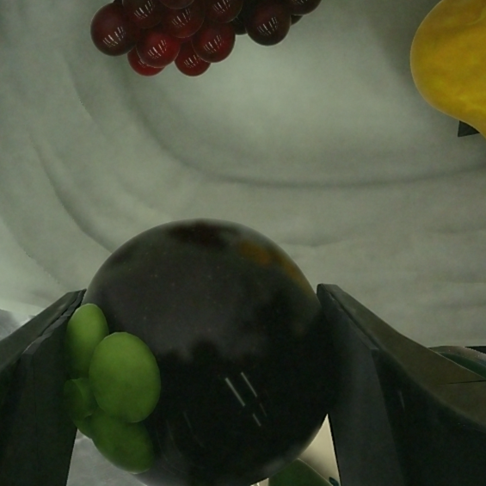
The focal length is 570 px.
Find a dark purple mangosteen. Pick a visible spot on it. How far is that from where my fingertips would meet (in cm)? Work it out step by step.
Where the fingertips would meet: pixel (199, 283), depth ≈ 14.4 cm
Dark purple mangosteen: pixel (170, 381), depth ≈ 10.7 cm
Ahead = object depth - fingertip depth = 10.7 - 14.4 = -3.7 cm
Right of the fingertips ≈ -0.6 cm
Down from the fingertips ≈ 1.5 cm
Total distance = sqrt(ahead^2 + right^2 + down^2) = sqrt((-3.7)^2 + (-0.6)^2 + 1.5^2) = 4.0 cm
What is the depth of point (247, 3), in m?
0.250
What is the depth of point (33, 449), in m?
0.103
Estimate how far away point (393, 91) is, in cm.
28.4
